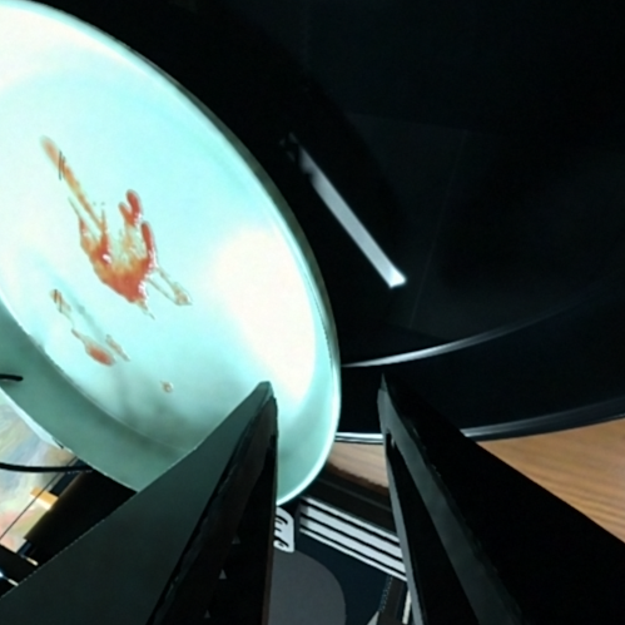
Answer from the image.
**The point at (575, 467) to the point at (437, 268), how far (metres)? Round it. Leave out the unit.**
0.10

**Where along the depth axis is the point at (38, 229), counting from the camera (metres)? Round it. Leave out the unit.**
0.14

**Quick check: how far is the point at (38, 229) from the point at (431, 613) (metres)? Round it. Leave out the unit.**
0.17

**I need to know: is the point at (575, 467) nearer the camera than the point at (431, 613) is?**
no

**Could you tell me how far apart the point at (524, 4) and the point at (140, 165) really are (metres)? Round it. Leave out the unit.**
0.10

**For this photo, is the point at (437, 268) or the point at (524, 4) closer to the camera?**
point at (524, 4)

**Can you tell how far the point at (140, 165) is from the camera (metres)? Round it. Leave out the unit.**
0.11

